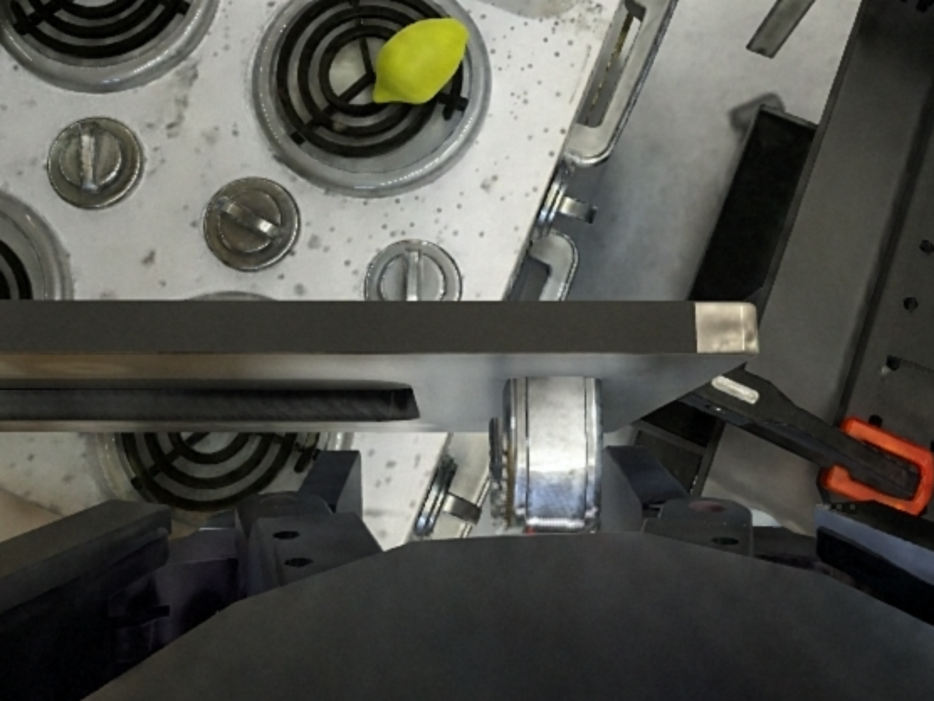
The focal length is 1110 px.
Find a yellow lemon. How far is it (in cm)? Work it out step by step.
Location: (409, 66)
Edges: (419, 104), (422, 20)
Size in the image = √((422 - 419)² + (104 - 20)²) = 84 px
Real size ≈ 4.4 cm
Distance = focal length × real size / size in the image = 1110 × 4.4 / 84 = 58.1 cm
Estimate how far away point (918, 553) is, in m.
0.12
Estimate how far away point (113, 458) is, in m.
0.57
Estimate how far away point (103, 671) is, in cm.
12.2
